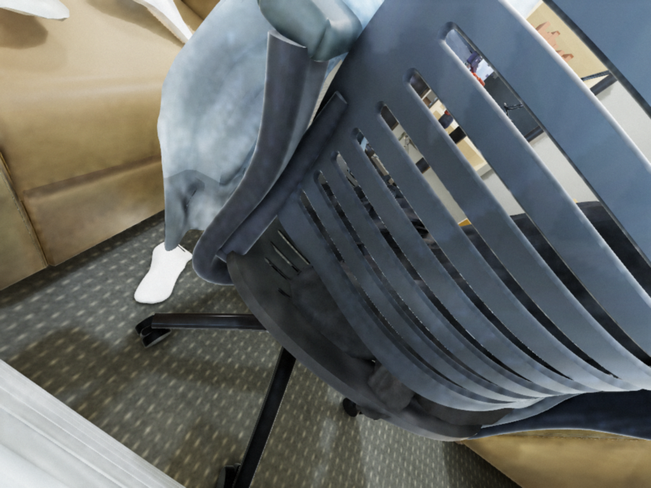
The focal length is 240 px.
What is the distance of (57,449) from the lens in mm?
106

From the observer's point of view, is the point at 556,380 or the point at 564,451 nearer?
the point at 556,380

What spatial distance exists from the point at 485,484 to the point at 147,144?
151.2 cm

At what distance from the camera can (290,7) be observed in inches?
5.16

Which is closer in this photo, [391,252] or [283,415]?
[391,252]

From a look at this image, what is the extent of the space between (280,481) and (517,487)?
1.098 meters

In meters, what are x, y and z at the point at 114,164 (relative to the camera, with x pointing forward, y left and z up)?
(0.404, 0.353, 0.134)

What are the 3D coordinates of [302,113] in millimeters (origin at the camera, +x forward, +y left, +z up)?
(184, 17, 100)

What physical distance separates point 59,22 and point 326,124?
45.8 cm

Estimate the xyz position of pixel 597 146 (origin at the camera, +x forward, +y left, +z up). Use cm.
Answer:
(10.7, -12.0, 4.3)

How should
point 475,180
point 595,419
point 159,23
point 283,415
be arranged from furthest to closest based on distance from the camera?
point 283,415 → point 159,23 → point 595,419 → point 475,180

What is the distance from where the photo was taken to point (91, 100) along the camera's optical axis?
12.91 inches

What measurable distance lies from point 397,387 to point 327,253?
0.714ft

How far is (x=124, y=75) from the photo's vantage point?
36.7 centimetres

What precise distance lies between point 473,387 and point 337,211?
0.992 ft

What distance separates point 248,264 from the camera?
292mm

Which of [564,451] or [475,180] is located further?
[564,451]

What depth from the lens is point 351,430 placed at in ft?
2.404

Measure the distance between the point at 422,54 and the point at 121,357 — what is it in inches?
28.81

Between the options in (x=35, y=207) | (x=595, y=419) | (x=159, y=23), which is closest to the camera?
(x=595, y=419)

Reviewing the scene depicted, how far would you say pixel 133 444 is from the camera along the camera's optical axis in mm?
476

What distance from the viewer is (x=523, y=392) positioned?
0.228 meters

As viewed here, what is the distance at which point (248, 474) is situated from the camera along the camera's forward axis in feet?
1.558
